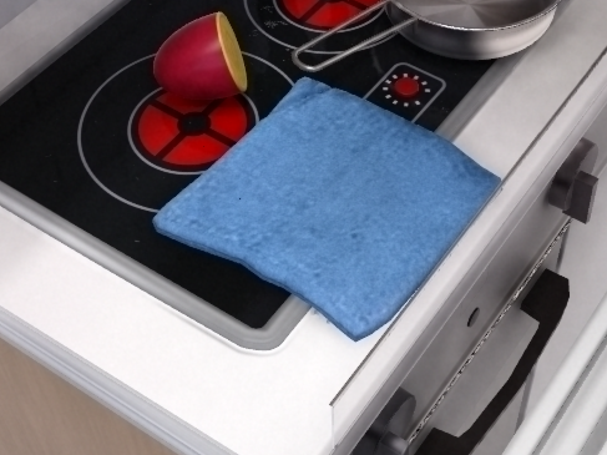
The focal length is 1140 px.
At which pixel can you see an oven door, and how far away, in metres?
[551, 294], 0.690 metres

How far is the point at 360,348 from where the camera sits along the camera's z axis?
1.525 feet

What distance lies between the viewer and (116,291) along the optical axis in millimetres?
487

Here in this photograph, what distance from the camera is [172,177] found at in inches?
20.51

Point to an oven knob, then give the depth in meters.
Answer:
[572,191], 0.625 meters

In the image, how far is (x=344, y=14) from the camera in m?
0.587

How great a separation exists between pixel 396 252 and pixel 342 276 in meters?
0.028

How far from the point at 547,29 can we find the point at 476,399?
0.801ft

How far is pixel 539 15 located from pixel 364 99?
9.2 cm

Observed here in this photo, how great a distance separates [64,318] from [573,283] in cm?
46.2

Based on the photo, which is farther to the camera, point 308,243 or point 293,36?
point 293,36

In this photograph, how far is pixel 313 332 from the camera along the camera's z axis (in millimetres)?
471

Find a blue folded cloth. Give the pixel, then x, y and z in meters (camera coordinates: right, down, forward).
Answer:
(325, 210), at (0.010, -0.008, 0.498)

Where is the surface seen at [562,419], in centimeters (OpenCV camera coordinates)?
(8.6, 6.4, 37.5)

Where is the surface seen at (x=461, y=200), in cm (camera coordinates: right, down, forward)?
(7.0, -1.2, 50.3)

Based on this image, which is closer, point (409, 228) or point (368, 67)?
point (409, 228)

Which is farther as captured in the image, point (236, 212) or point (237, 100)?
point (237, 100)

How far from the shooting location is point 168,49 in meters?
0.530

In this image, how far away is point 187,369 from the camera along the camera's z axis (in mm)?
462

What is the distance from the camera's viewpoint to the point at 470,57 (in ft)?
1.822
